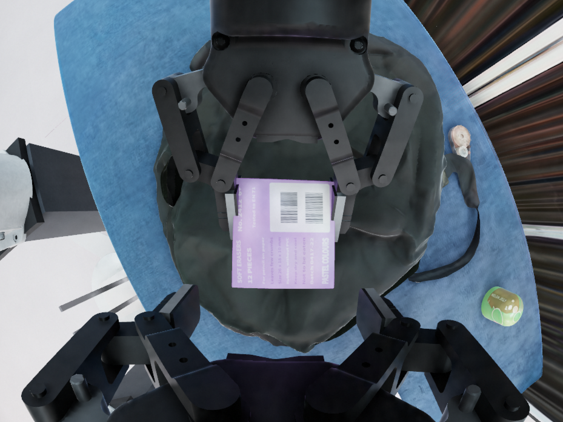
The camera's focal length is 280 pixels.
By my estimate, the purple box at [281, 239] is 16.9 cm from the camera.
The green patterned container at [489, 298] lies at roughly 34.4 cm from the camera.
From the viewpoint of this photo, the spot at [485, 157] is 36.0 cm away.
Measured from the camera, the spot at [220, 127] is 33.4 cm away.
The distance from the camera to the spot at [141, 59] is 36.0 cm.
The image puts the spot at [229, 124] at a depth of 34.2 cm.
